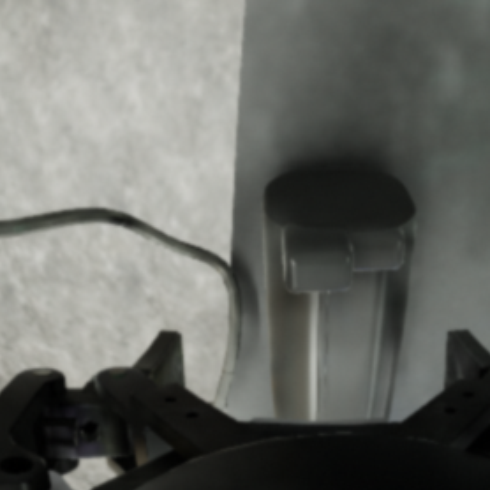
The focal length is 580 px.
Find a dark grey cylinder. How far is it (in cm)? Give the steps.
Pixel: (363, 286)
Opposite edges: (266, 294), (408, 294)
Span in the image = 408 - 266 = 142 px
Actual span: about 4.4 cm
Depth = focal length * actual span / span in the image = 580 * 4.4 / 142 = 18.0 cm
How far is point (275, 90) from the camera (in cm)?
18.5
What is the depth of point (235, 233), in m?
0.206
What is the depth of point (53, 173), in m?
1.037
